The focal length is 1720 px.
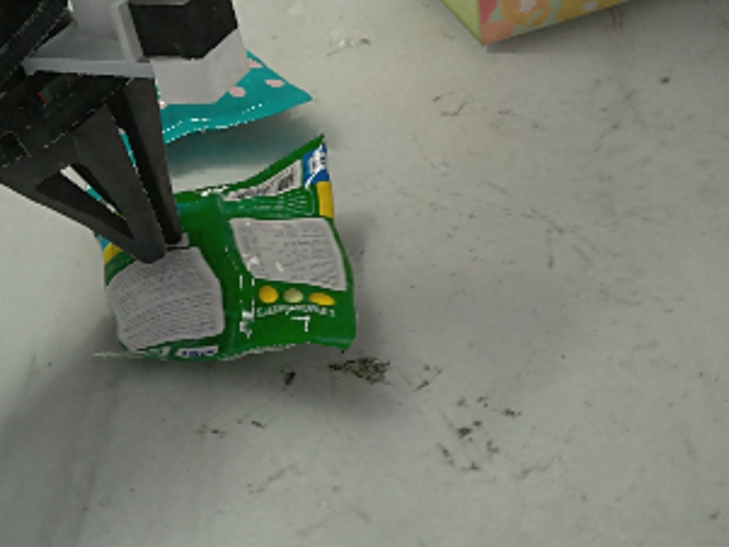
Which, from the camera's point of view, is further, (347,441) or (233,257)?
(233,257)

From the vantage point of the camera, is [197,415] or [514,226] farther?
[514,226]

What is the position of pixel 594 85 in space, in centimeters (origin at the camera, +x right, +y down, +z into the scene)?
(11.9, -9.7, 89.6)

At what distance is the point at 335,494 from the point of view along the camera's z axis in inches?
26.80

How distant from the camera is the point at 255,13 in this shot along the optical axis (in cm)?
101.5

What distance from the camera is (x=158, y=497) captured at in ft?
2.275

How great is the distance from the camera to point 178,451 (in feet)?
2.342

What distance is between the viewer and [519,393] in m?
0.714

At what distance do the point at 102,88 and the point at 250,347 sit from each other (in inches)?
5.03

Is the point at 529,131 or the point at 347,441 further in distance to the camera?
the point at 529,131

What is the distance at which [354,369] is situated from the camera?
740 mm

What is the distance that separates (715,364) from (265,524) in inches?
7.69

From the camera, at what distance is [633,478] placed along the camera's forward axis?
666 mm

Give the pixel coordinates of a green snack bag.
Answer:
(282, 243)

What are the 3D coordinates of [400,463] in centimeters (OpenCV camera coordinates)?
(1.4, 7.6, 69.0)

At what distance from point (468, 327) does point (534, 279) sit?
0.139 ft

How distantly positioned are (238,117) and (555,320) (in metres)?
0.223

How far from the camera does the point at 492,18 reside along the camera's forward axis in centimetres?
93.1
